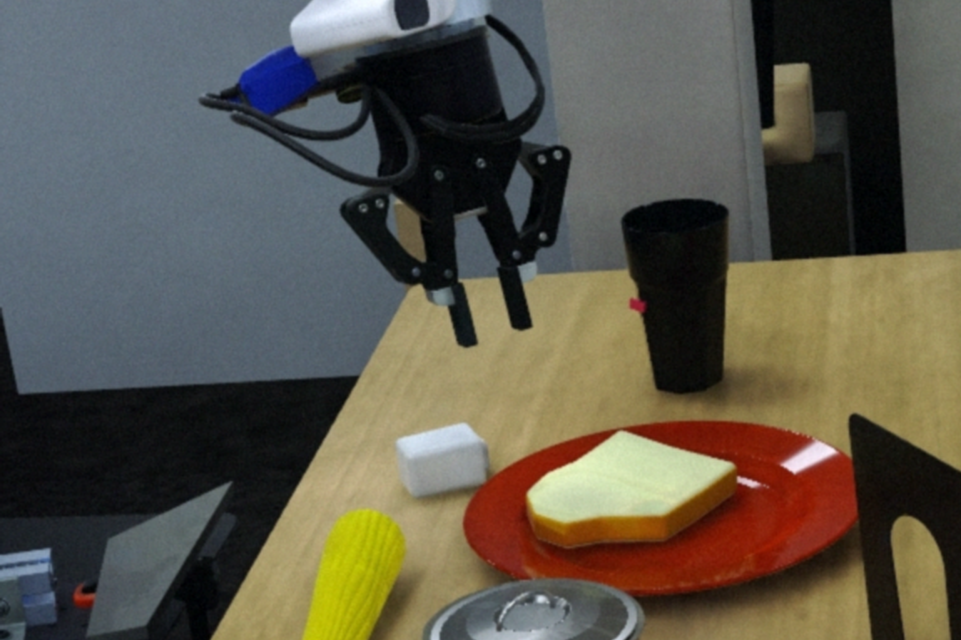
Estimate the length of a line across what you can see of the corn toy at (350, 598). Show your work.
Actual size ≈ 4.3 cm
Edges: (314, 587), (382, 608)
Size in the image = √((382 − 314)² + (608 − 587)²) = 71 px
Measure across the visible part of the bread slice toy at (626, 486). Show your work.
Actual size ≈ 13.7 cm
Edges: (526, 494), (736, 479)
Size in the image = √((736 − 526)² + (494 − 479)²) = 211 px
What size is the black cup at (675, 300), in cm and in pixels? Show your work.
Actual size ≈ 14.3 cm
Edges: (675, 199), (675, 393)
Size in the image = 393 − 199 = 194 px
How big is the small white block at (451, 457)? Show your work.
Actual size ≈ 6.2 cm
Edges: (399, 470), (487, 450)
Size in the image = √((487 − 399)² + (470 − 450)²) = 90 px
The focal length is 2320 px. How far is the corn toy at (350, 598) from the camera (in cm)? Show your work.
Distance = focal length × actual size ÷ size in the image = 2320 × 4.3 ÷ 71 = 140.5 cm
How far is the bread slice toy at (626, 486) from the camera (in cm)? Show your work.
Distance = focal length × actual size ÷ size in the image = 2320 × 13.7 ÷ 211 = 150.6 cm
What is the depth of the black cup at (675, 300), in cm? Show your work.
Distance = focal length × actual size ÷ size in the image = 2320 × 14.3 ÷ 194 = 171.0 cm
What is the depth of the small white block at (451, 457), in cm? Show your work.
Distance = focal length × actual size ÷ size in the image = 2320 × 6.2 ÷ 90 = 159.8 cm
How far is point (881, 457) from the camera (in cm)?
121.3
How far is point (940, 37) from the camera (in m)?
2.609
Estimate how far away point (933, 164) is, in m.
2.663
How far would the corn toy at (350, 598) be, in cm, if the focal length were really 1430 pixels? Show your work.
Distance = focal length × actual size ÷ size in the image = 1430 × 4.3 ÷ 71 = 86.6 cm
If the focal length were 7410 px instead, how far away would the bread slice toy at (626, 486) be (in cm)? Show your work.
Distance = focal length × actual size ÷ size in the image = 7410 × 13.7 ÷ 211 = 481.1 cm
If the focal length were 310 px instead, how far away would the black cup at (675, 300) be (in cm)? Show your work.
Distance = focal length × actual size ÷ size in the image = 310 × 14.3 ÷ 194 = 22.9 cm
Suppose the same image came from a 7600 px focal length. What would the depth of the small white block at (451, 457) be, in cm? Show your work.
Distance = focal length × actual size ÷ size in the image = 7600 × 6.2 ÷ 90 = 523.6 cm
